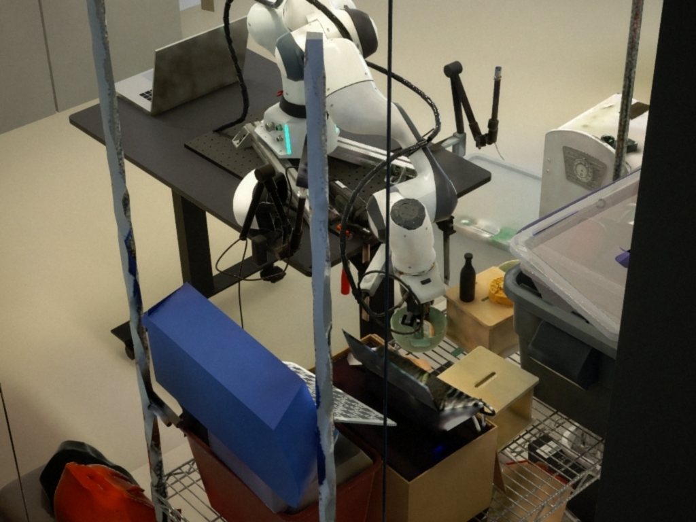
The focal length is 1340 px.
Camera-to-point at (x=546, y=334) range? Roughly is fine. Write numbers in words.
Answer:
Two hundred forty-eight centimetres.
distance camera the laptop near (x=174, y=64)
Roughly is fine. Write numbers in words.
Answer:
Three hundred fifty-one centimetres.
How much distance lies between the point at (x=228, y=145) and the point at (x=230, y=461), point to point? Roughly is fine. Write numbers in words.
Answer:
One hundred thirty-seven centimetres.
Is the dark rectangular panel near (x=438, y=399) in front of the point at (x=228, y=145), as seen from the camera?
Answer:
Yep.
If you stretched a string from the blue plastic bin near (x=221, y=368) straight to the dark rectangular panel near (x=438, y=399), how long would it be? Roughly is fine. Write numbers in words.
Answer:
Forty-three centimetres.
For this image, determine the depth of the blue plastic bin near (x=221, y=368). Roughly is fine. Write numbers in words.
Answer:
Two hundred three centimetres.
